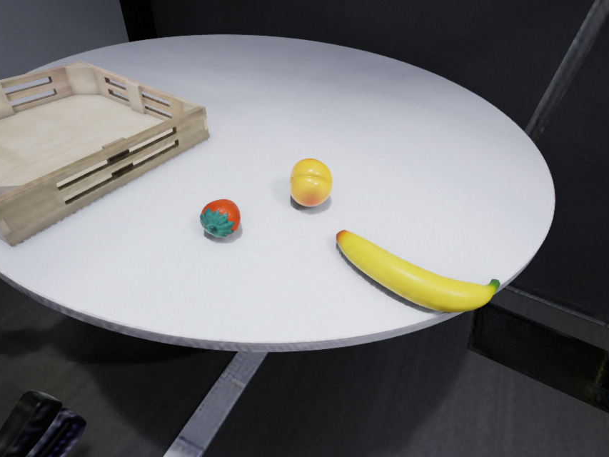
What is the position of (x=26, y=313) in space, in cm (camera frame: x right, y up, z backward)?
(-87.1, -26.6, -115.5)

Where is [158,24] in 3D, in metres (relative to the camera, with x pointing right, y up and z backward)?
(-0.578, 0.814, -1.436)

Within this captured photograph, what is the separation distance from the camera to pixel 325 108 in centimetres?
70.7

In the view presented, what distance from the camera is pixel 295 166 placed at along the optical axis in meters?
0.447

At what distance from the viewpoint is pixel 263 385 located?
1.033 meters

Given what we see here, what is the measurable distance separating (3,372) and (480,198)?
128.3cm

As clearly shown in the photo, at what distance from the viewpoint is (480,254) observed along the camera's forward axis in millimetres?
427

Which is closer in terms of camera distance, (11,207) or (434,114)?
(11,207)

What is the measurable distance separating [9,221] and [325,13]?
3.453ft

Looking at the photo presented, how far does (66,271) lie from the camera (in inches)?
14.44

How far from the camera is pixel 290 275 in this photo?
38.2cm

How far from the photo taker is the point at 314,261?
399 millimetres

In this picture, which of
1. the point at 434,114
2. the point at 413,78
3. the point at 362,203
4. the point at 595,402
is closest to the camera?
the point at 362,203

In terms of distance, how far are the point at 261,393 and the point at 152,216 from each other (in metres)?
0.761

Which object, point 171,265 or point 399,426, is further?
point 399,426

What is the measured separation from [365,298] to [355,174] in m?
0.233

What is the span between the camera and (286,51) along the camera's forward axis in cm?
95.8
